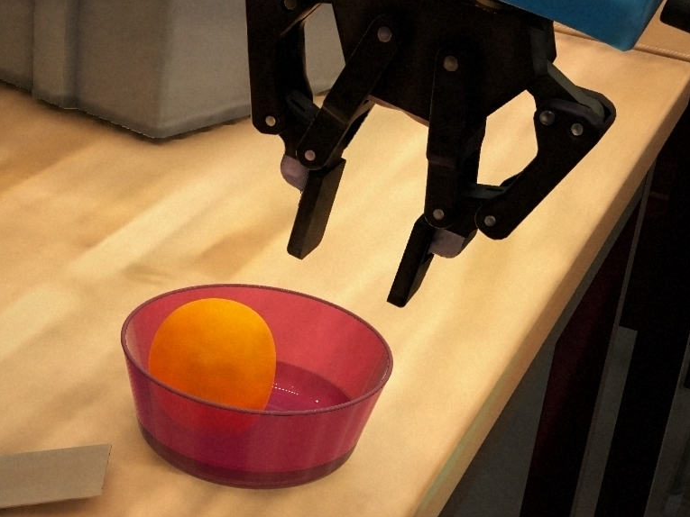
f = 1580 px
Prompt: Depth estimate for the cardboard strip at (59, 484), please.
1: 33.6 cm
2: 63.7 cm
Response: 2: 63.7 cm

Prompt: What's the depth of point (564, 14) in this frame?
1: 83.3 cm
2: 43.2 cm
Response: 2: 43.2 cm

Prompt: Let me check the distance from point (685, 266) to the cardboard strip at (59, 484).
1: 94.7 cm
2: 162.7 cm
Response: 1: 94.7 cm

